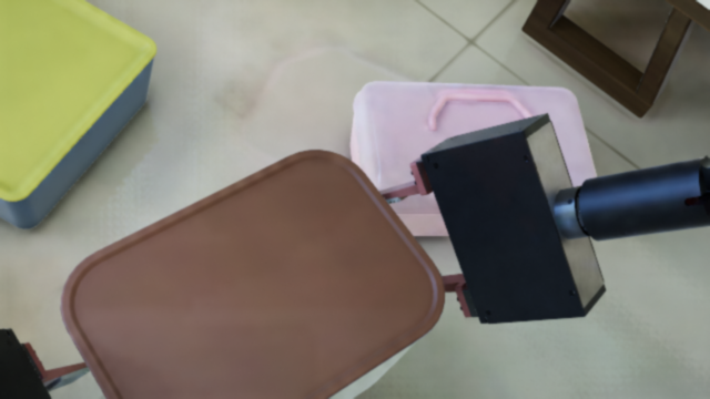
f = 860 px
How far from the camera would you say pixel (212, 360) is, in centimetres?
58.1cm.
Judging by depth only, is pixel (625, 67) nearer to the viewer than the brown box lid located at (209, 292)? Write 1 for yes and 0 for no.
0
Let me know whether the lidded box located at (113, 122) is farther from the camera than 60cm. Write 1 for yes and 0 for no.
1
